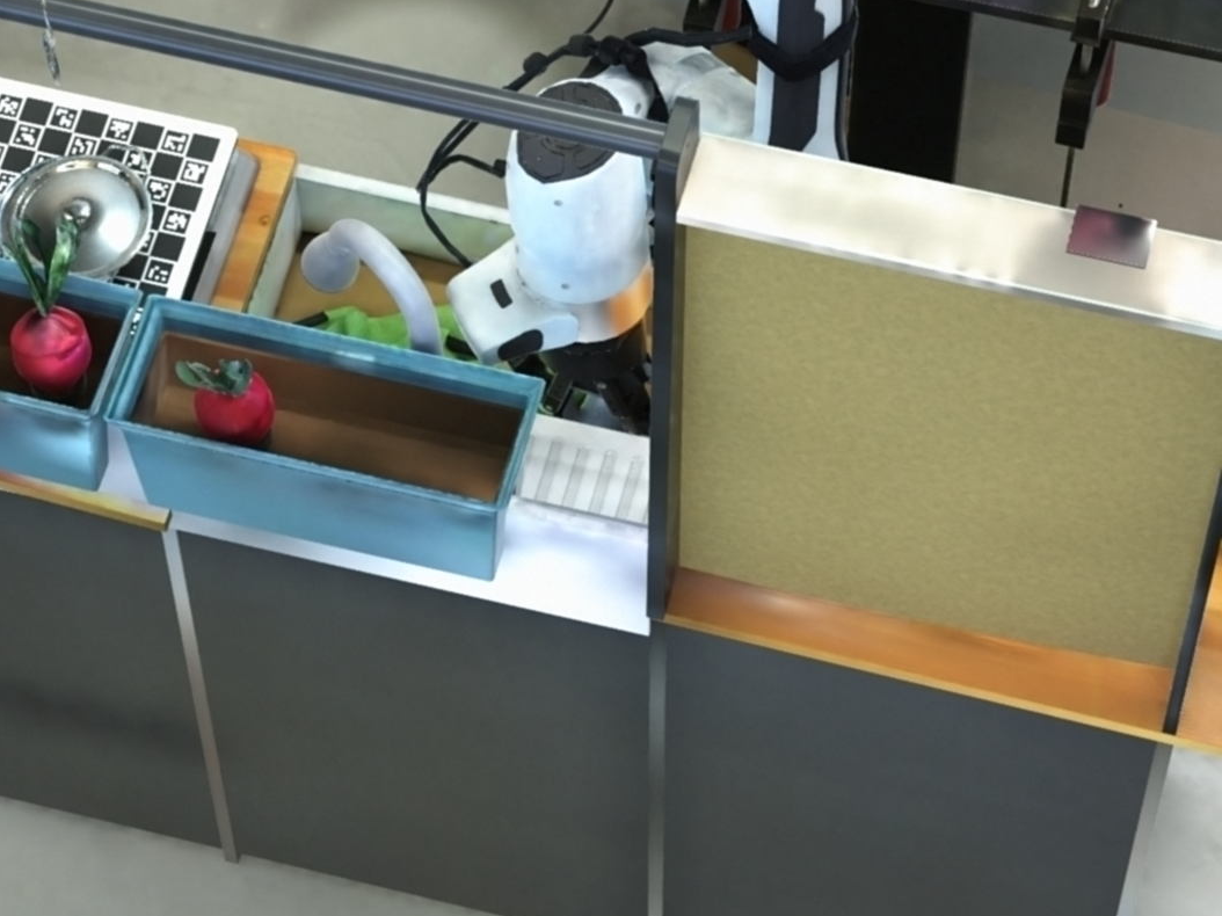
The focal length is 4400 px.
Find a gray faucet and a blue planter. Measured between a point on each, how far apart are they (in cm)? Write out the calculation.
Gray faucet: pixel (328, 270), depth ~ 281.8 cm
Blue planter: pixel (329, 462), depth ~ 280.0 cm
Offset across the image ~ 12.3 cm
Depth offset = 281.8 - 280.0 = 1.8 cm
Total distance = sqrt(offset across the image**2 + depth offset**2) = sqrt(12.3**2 + 1.8**2) = 12.4 cm
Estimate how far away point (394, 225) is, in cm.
306.9
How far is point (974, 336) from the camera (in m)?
2.531
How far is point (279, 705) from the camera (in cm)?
314.1
